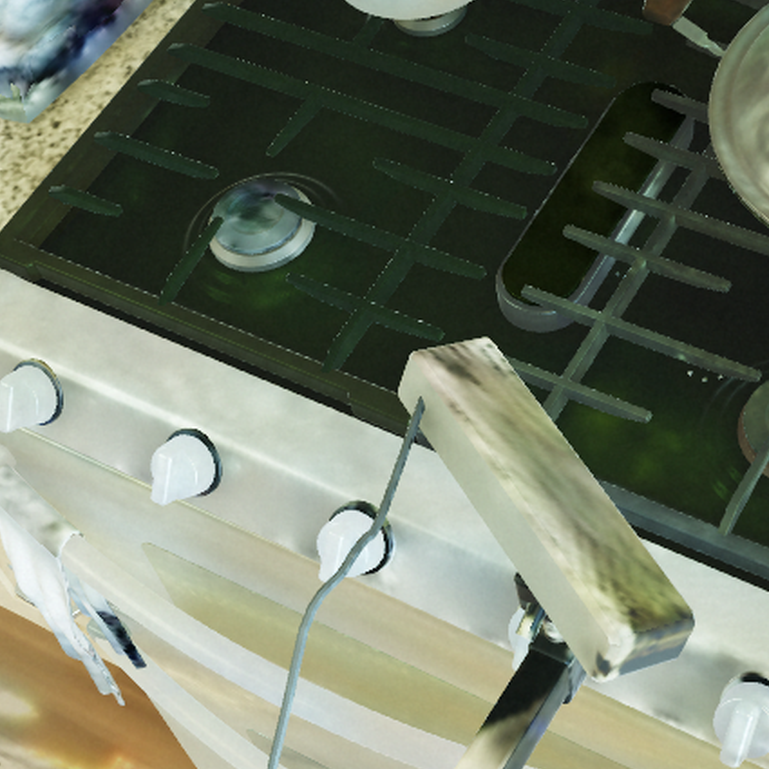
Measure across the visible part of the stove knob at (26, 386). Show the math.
Physical size ≈ 4.3 cm
Opposite edges: (26, 365), (26, 426)
Size in pixels = 426 − 365 = 61 px
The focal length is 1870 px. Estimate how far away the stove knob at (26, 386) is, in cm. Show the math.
Depth = focal length × physical size ÷ size in pixels = 1870 × 4.3 ÷ 61 = 131.8 cm
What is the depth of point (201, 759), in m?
1.924
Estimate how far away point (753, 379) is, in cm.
119.7
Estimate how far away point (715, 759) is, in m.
1.162
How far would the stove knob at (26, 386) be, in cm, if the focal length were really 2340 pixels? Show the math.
Depth = focal length × physical size ÷ size in pixels = 2340 × 4.3 ÷ 61 = 165.0 cm
